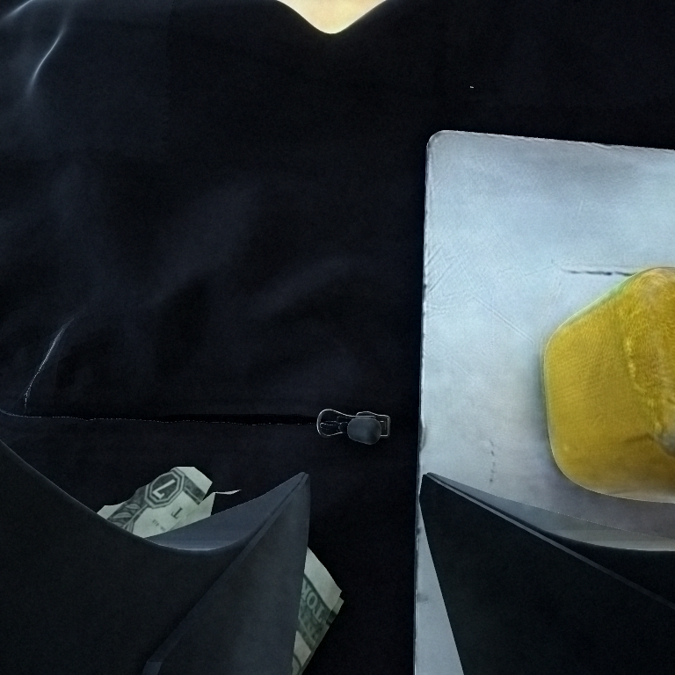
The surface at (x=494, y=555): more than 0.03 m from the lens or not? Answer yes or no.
Yes.
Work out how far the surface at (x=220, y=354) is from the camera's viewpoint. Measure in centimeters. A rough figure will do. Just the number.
16
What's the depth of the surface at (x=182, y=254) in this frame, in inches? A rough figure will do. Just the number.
7
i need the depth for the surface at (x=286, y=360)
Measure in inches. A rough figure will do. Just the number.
6
